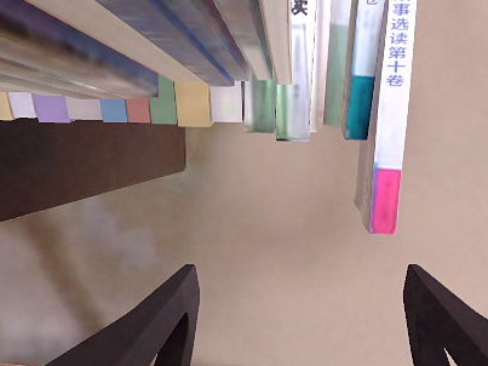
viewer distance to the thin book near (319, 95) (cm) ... 27.8
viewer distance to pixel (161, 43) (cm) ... 10.8
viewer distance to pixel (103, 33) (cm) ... 10.4
